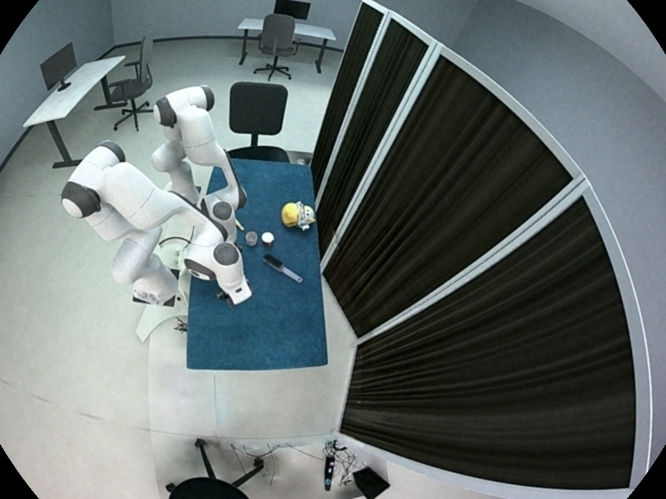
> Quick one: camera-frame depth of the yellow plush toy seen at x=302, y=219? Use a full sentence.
Measured from the camera, the yellow plush toy seen at x=302, y=219 is 1.268 metres away.
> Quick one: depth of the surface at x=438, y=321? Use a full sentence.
Measured from the camera, the surface at x=438, y=321 is 0.927 metres away.
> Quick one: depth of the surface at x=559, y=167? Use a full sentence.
Measured from the camera, the surface at x=559, y=167 is 0.479 metres away.
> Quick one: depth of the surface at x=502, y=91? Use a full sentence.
Measured from the camera, the surface at x=502, y=91 is 0.527 metres away.
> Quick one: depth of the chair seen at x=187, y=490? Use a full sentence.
Measured from the camera, the chair seen at x=187, y=490 is 0.764 metres away.
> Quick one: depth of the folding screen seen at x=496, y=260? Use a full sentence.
Measured from the camera, the folding screen seen at x=496, y=260 is 0.702 metres away.
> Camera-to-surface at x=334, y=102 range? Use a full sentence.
Measured from the camera, the surface at x=334, y=102 is 1.679 metres away.
